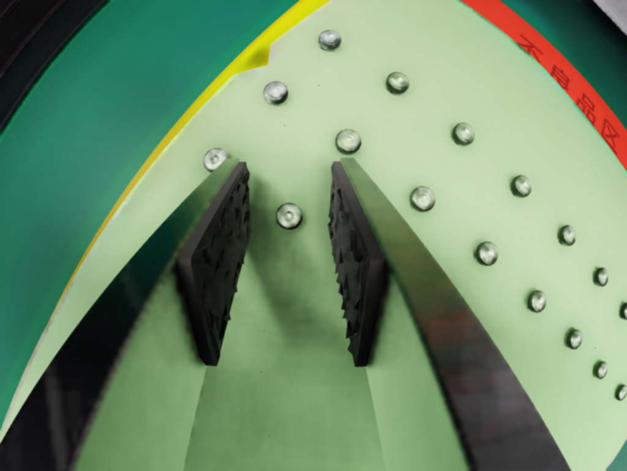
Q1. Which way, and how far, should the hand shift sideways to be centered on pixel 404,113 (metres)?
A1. 0.04 metres right or so.

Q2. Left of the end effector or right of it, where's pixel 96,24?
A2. Left, that's it.

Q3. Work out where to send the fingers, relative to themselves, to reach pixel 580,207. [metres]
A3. 0.13 metres right, 0.01 metres down and 0.01 metres forward, relative to the hand.

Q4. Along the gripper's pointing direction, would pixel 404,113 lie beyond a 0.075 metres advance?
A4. no

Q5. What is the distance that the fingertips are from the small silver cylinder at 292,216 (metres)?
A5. Roughly 0.01 metres.

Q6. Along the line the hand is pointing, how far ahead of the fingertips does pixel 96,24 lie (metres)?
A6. Approx. 0.07 metres.

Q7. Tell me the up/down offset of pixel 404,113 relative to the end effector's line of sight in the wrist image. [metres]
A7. You need 0.02 metres up.

